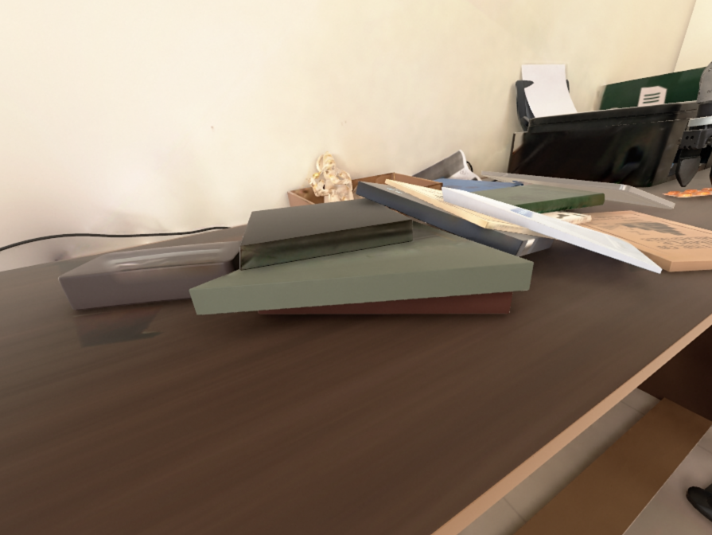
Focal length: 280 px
Operator: closer one? the navy book located at x=420, y=212 / the translucent plastic sheet located at x=626, y=191
Answer in a sentence.
Robot: Out of the navy book located at x=420, y=212 and the translucent plastic sheet located at x=626, y=191, closest to the camera is the navy book.
Operator: closer one? the dark book located at x=373, y=222 / the grey green book located at x=278, y=286
Answer in a sentence.
Robot: Out of the dark book located at x=373, y=222 and the grey green book located at x=278, y=286, closest to the camera is the grey green book.
Operator: closer one? the light blue book located at x=464, y=200 / pixel x=708, y=500
Answer in a sentence.
Robot: Out of the light blue book located at x=464, y=200 and pixel x=708, y=500, closest to the camera is the light blue book located at x=464, y=200.
Operator: closer one? pixel x=223, y=472 / pixel x=668, y=232
Answer in a sentence.
Robot: Out of pixel x=223, y=472 and pixel x=668, y=232, closest to the camera is pixel x=223, y=472.
Operator: closer one? pixel x=104, y=147 / pixel x=158, y=461
Answer in a sentence.
Robot: Out of pixel x=104, y=147 and pixel x=158, y=461, closest to the camera is pixel x=158, y=461.
Operator: closer one? pixel x=126, y=142 / pixel x=555, y=411
Answer in a sentence.
Robot: Out of pixel x=126, y=142 and pixel x=555, y=411, closest to the camera is pixel x=555, y=411.
Operator: Estimate the real-world distance between the navy book located at x=420, y=212 and the dark book located at x=373, y=222. I need it in millimeters. Answer in a sentence.
Robot: As the crow flies, the navy book located at x=420, y=212 to the dark book located at x=373, y=222 is 72 millimetres.
